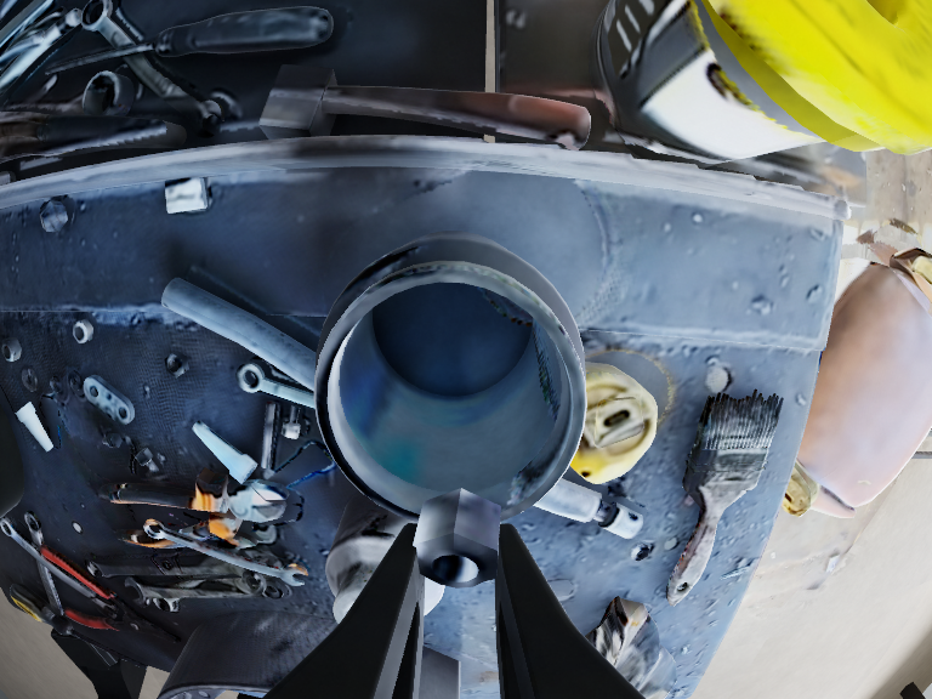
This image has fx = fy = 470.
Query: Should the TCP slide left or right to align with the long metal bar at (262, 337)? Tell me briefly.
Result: Left, that's it.
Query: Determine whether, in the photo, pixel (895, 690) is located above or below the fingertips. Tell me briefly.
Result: Pixel (895, 690) appears below the fingertips in the photo.
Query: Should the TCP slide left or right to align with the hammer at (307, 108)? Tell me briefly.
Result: Left, that's it.
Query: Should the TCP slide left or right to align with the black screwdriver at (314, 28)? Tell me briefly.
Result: Left, that's it.
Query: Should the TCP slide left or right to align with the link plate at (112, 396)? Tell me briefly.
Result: Left, that's it.
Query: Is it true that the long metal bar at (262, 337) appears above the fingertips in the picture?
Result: Yes.
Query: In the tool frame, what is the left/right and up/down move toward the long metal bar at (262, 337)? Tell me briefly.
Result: The gripper should go 9.8 cm left and 1.8 cm down.
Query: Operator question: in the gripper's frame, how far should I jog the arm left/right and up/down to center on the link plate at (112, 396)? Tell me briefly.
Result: Go 22.3 cm left and 6.0 cm down.
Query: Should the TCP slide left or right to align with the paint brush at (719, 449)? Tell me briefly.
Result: Right, that's it.
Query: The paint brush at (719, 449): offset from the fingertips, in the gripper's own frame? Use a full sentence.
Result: Move the gripper 14.9 cm right, 8.8 cm down and 12.9 cm forward.
